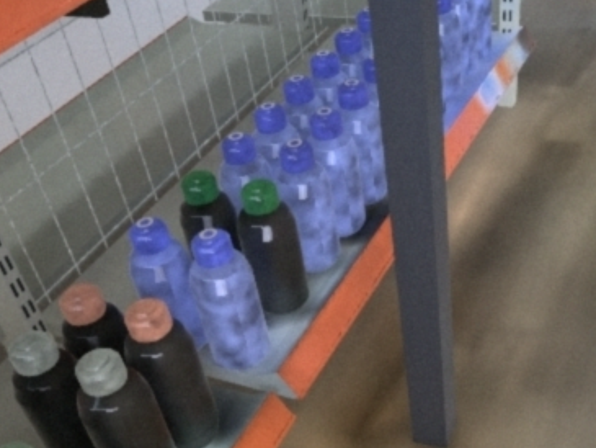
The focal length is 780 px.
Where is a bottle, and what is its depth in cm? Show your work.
Location: (217, 304)
Edges: (197, 308), (256, 289)
Size in the image = sqrt((256 - 197)**2 + (308 - 289)**2) = 62 px
True size ~ 6.3 cm
Depth = focal length * true size / size in the image = 780 * 6.3 / 62 = 79.3 cm
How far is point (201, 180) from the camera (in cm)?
85.5
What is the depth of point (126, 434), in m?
0.681
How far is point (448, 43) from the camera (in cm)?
118.9
